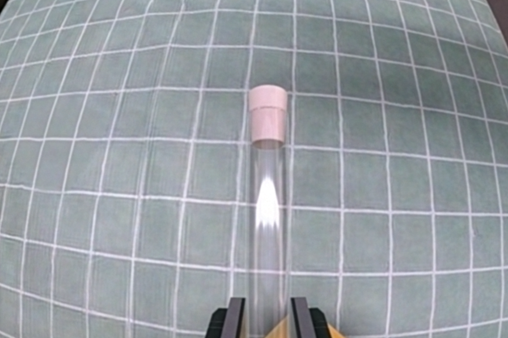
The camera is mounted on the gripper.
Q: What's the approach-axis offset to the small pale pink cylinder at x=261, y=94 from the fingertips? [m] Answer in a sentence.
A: The approach depth from the fingertips to the small pale pink cylinder at x=261, y=94 is about 0.03 meters.
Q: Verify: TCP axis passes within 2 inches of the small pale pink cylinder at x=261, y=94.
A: Nope
